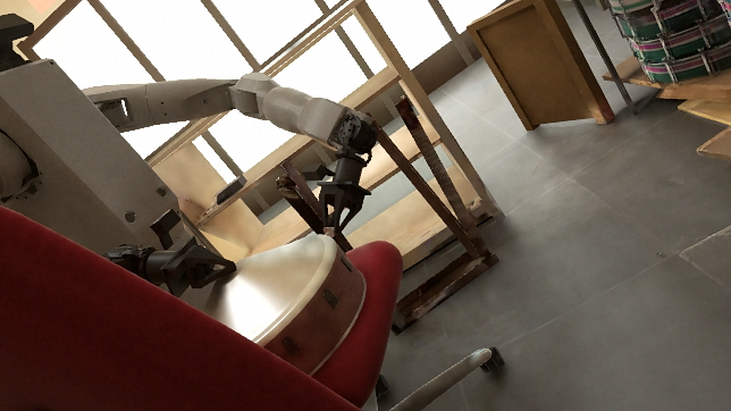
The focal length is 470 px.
| the brown wooden panel seen at (532,23) depth estimate (cm) | 168.6 |
| nearer to lens (the dark brown frame stand seen at (429,300) / the surface at (515,395)) | surface at (515,395) |
| the surface at (515,395) to the surface at (92,153) straight line (cm) | 106.9 |
| the surface at (269,90) farther than the surface at (236,274) by (cm) | 44.0 |
| est. distance the brown wooden panel seen at (532,23) to the dark brown frame stand seen at (429,300) (cm) | 104.6 |
| distance from the surface at (724,385) to the surface at (236,274) (cm) | 81.4 |
| lens-to-surface at (724,385) distance (cm) | 77.1 |
